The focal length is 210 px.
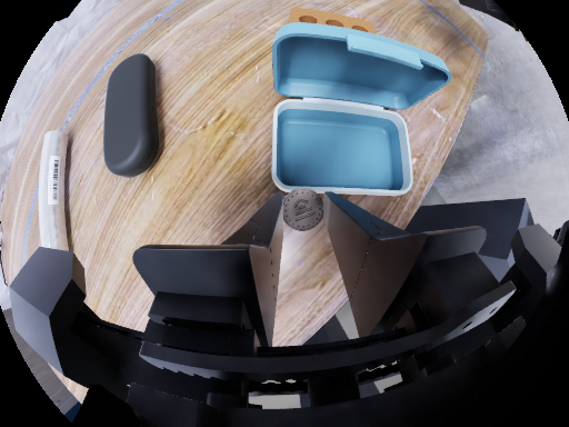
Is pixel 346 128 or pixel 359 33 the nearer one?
pixel 359 33

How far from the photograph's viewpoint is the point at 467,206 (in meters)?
0.362

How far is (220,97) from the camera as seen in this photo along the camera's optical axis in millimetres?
180

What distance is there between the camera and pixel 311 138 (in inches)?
7.01

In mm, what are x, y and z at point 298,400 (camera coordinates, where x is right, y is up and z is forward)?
(99, -1332, 1033)

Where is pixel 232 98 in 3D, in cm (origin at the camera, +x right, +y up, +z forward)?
(-5.2, 11.5, 18.0)

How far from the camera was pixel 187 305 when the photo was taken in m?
0.041

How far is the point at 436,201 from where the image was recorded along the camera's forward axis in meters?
1.070

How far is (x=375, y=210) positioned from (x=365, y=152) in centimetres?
5.6

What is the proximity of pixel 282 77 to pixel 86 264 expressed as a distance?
312mm

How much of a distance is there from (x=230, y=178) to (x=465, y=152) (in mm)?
1060

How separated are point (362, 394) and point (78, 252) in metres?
0.564

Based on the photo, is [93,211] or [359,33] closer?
[359,33]

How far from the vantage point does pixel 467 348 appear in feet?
0.104

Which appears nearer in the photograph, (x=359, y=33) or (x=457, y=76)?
(x=359, y=33)

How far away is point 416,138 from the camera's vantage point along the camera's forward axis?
0.184m

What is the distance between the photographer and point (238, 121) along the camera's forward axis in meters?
0.180
